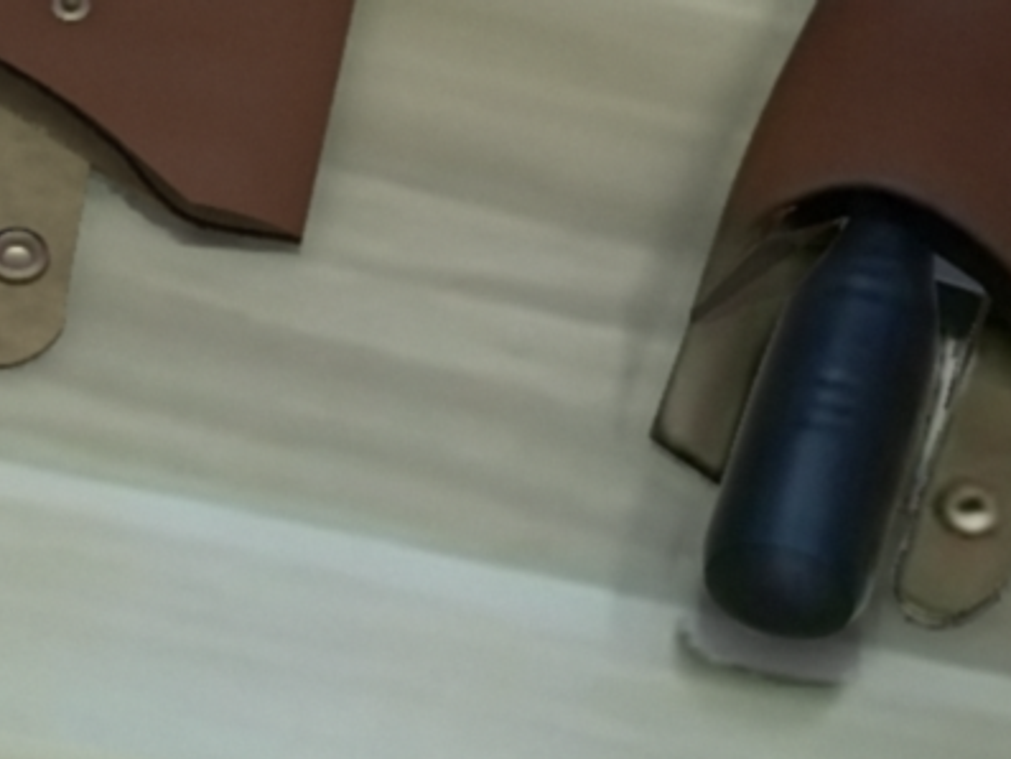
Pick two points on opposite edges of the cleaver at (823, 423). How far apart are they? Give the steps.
True size ~ 3.2 cm
Edges: (749, 395), (911, 457)
Size in pixels = sqrt((911 - 749)**2 + (457 - 395)**2) = 173 px
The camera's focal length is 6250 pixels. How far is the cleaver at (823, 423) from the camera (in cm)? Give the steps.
Depth = focal length * true size / size in pixels = 6250 * 3.2 / 173 = 115.6 cm
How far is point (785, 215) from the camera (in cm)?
117.0
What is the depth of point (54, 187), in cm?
119.2
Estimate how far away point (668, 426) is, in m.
1.167
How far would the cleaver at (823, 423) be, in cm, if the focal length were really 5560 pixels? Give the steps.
Depth = focal length * true size / size in pixels = 5560 * 3.2 / 173 = 102.8 cm
